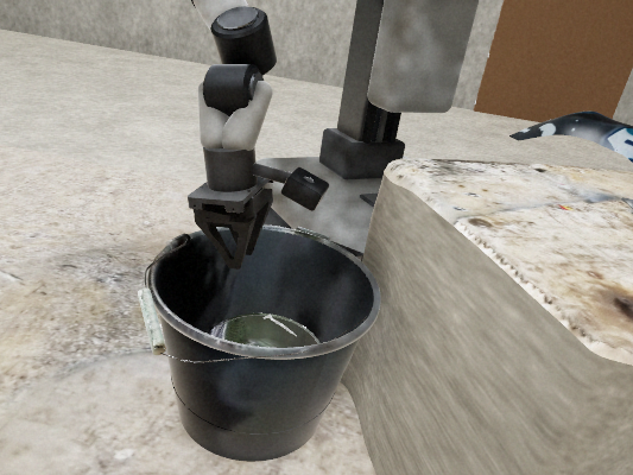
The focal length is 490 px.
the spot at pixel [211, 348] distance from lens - 20.5 inches.
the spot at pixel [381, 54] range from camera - 36.8 inches.
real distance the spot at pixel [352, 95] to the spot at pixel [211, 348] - 29.2 inches.
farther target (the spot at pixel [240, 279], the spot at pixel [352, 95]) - The spot at pixel [352, 95].
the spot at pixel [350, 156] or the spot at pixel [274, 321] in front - The spot at pixel [274, 321].
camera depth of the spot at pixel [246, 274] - 30.5 inches.
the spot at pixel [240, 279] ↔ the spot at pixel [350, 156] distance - 17.4 inches.
